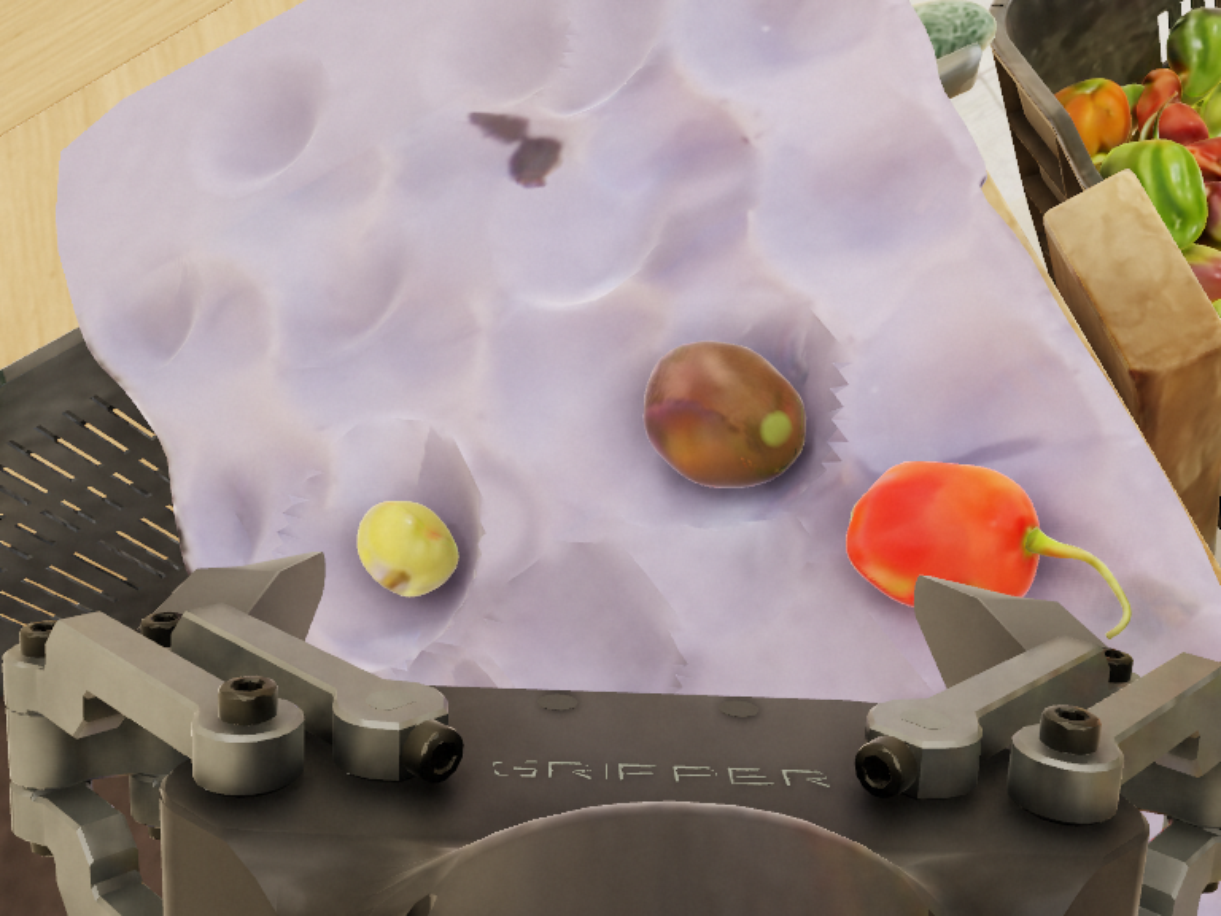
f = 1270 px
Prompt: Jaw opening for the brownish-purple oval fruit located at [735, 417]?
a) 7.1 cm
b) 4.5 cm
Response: b)

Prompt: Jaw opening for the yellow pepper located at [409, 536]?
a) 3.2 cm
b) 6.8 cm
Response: a)

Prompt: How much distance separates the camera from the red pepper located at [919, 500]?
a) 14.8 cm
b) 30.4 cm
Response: b)

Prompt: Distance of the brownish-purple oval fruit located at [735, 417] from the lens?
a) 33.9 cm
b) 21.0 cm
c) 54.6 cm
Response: a)

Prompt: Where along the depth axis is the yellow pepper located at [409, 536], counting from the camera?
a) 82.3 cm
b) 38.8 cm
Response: b)

